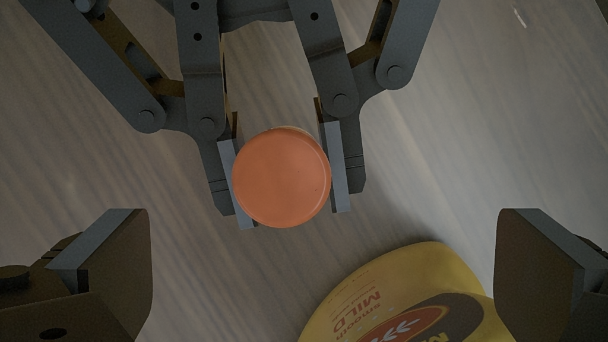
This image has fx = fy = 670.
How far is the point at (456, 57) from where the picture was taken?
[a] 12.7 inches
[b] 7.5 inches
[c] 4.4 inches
[a] 12.7 inches
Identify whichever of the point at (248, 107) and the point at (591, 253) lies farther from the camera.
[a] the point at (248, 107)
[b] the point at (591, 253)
[a] the point at (248, 107)
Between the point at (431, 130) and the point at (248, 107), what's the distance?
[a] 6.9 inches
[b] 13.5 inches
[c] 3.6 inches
[c] 3.6 inches
